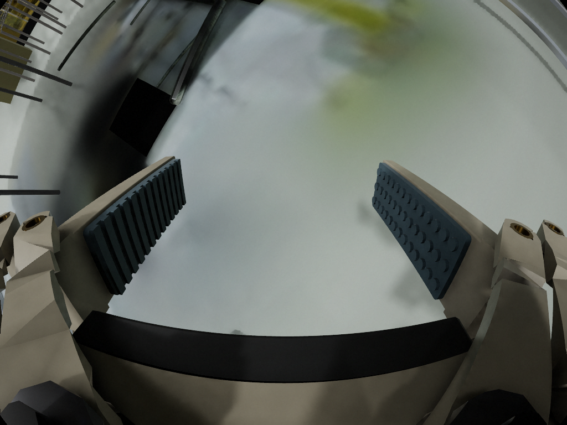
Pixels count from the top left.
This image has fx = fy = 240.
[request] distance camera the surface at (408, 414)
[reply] The camera sees the surface at (408, 414) at a depth of 1.3 cm.
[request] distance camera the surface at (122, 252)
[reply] The camera sees the surface at (122, 252) at a depth of 5.1 cm.
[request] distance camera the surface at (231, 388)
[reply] The camera sees the surface at (231, 388) at a depth of 1.6 cm.
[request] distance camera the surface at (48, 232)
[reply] The camera sees the surface at (48, 232) at a depth of 2.6 cm.
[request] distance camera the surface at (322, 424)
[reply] The camera sees the surface at (322, 424) at a depth of 1.3 cm.
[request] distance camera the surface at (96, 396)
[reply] The camera sees the surface at (96, 396) at a depth of 1.0 cm.
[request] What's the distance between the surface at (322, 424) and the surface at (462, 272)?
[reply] The estimated distance from the surface at (462, 272) to the surface at (322, 424) is 4.7 cm.
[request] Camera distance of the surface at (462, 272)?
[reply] The camera sees the surface at (462, 272) at a depth of 4.2 cm.
